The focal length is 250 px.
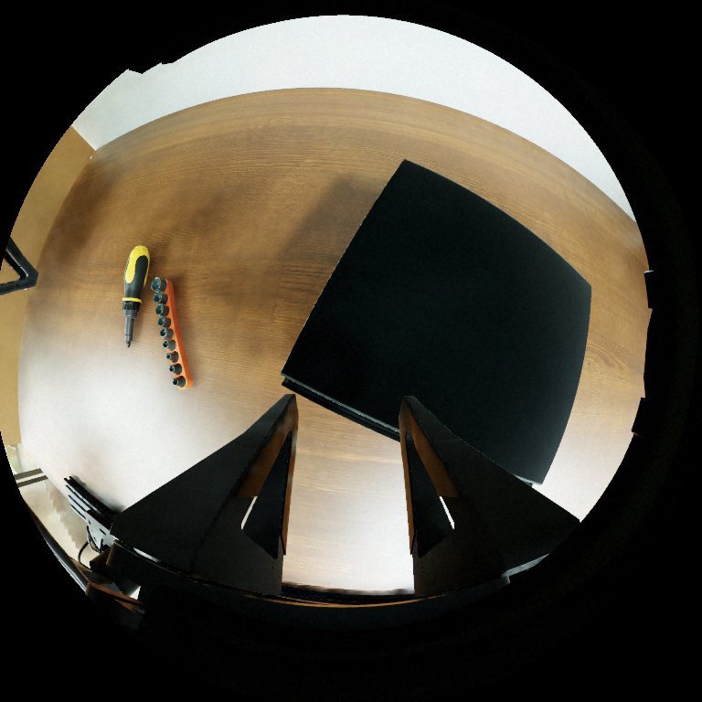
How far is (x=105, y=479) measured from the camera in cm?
19.1

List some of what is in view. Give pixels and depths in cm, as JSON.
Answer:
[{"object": "orange socket strip", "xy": [175, 321], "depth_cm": 20.7}, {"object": "black box", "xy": [440, 249], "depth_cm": 13.9}]

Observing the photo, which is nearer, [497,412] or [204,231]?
[497,412]

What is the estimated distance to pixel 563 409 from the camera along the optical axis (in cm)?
13.3

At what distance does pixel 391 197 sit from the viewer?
5.58 inches

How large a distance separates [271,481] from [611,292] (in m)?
0.51

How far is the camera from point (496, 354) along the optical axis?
13.4 centimetres

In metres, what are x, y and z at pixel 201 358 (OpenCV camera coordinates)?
(-0.146, 0.008, 0.212)

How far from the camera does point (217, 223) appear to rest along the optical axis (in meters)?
0.23

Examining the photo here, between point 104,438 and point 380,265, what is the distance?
1.266 feet

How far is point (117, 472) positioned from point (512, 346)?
1.460 ft

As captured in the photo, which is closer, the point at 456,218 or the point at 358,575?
the point at 456,218

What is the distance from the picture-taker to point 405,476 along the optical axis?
0.287ft

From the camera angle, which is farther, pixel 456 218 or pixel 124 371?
pixel 124 371

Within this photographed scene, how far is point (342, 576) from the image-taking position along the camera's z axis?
19.5cm

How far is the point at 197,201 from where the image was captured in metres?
0.23

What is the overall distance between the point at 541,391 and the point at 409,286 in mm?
116

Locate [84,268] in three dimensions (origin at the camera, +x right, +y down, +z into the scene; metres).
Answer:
(-0.432, -0.134, 0.216)
